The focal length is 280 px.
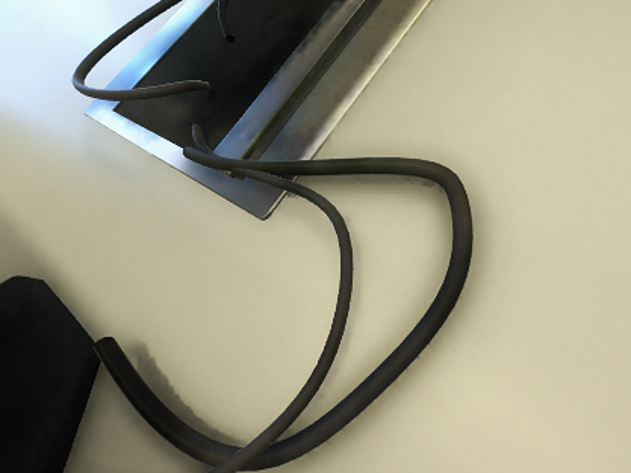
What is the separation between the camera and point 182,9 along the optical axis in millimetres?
225

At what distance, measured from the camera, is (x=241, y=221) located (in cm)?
12.2

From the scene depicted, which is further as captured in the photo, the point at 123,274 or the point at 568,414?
the point at 123,274

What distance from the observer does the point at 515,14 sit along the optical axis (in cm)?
10.4

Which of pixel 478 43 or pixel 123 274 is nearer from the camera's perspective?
pixel 478 43

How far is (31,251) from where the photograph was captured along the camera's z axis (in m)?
0.177

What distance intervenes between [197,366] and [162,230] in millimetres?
63

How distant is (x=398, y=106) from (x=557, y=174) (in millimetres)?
63

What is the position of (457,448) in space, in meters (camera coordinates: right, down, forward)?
(0.035, 0.051, 0.056)

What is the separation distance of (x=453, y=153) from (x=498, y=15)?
0.222 ft

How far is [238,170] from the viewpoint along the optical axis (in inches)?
4.89

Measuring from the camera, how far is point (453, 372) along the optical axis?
6.3cm

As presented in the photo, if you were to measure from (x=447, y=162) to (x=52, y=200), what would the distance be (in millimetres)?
203

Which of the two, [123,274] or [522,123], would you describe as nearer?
[522,123]

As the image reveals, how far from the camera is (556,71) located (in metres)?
0.085

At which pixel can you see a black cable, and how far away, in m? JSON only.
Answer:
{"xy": [441, 309], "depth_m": 0.066}

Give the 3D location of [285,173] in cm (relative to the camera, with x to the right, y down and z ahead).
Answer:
(-0.7, -2.2, 11.3)

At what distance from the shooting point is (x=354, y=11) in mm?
140
